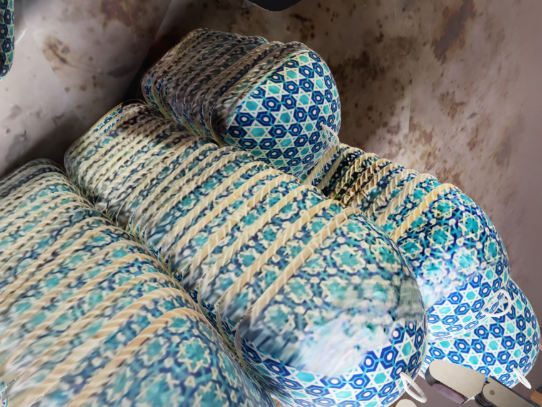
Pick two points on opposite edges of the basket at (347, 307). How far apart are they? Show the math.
Actual size ≈ 20.3 cm
Edges: (282, 271), (424, 402)
Size in pixels = sqrt((424 - 282)^2 + (402 - 271)^2) = 193 px
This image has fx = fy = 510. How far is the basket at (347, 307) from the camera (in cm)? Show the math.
Distance = focal length * actual size / size in pixels = 510 * 20.3 / 193 = 53.6 cm
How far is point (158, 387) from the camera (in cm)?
45.4
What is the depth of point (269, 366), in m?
0.527
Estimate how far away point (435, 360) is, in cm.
52.2
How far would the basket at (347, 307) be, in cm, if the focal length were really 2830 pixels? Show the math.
Distance = focal length * actual size / size in pixels = 2830 * 20.3 / 193 = 297.7 cm
